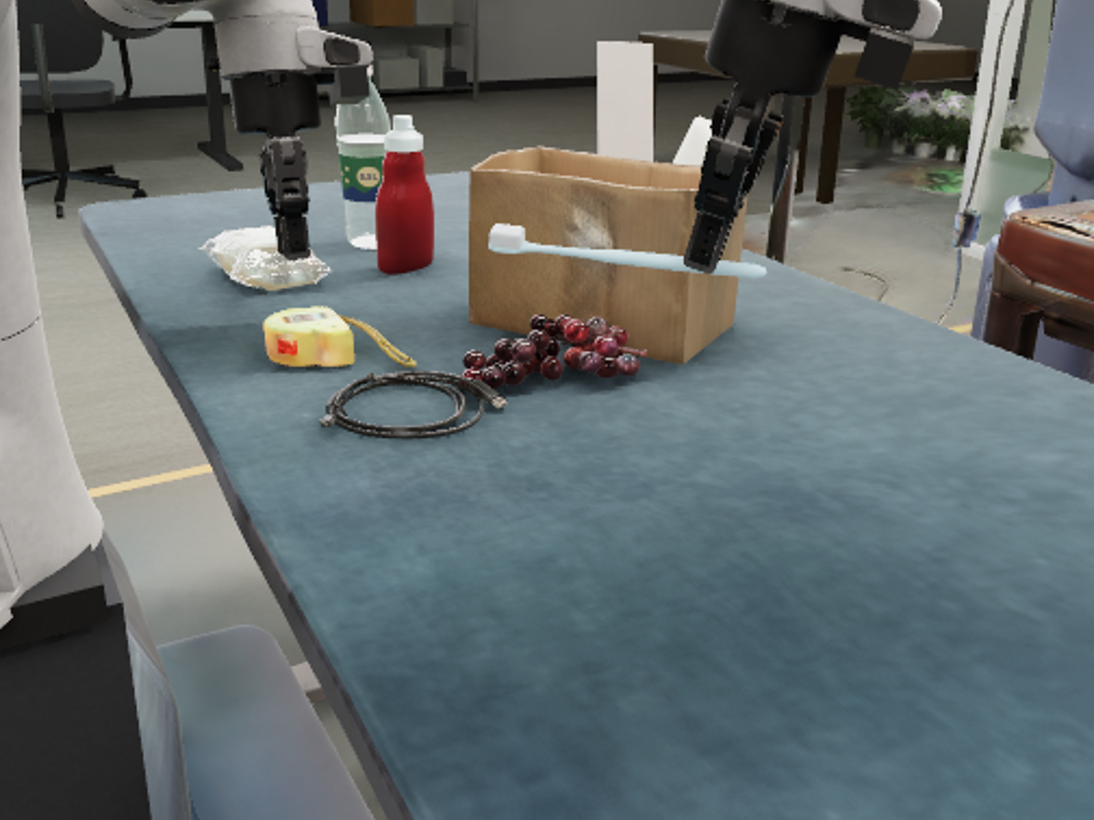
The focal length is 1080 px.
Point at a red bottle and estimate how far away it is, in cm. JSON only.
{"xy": [398, 254], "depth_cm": 119.6}
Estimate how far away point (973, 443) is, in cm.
84.1
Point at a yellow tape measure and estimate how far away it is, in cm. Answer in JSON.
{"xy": [302, 335], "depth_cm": 93.7}
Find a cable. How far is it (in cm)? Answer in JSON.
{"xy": [357, 426], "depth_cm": 82.6}
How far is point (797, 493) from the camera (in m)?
0.76
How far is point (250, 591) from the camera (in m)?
1.93
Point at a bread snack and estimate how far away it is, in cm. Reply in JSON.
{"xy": [261, 265], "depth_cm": 112.3}
